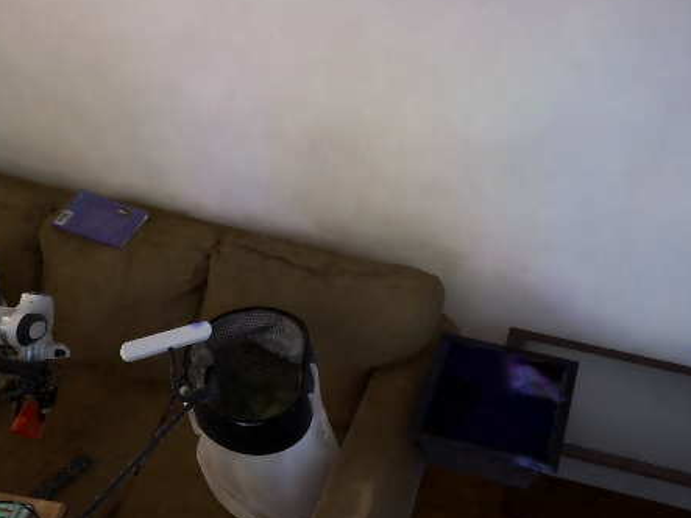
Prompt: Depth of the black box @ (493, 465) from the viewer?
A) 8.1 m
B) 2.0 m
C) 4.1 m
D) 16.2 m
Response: B)

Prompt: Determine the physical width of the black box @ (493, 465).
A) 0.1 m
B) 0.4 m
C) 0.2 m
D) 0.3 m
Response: B)

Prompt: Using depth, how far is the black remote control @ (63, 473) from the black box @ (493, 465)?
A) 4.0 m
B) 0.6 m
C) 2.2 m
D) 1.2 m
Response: D)

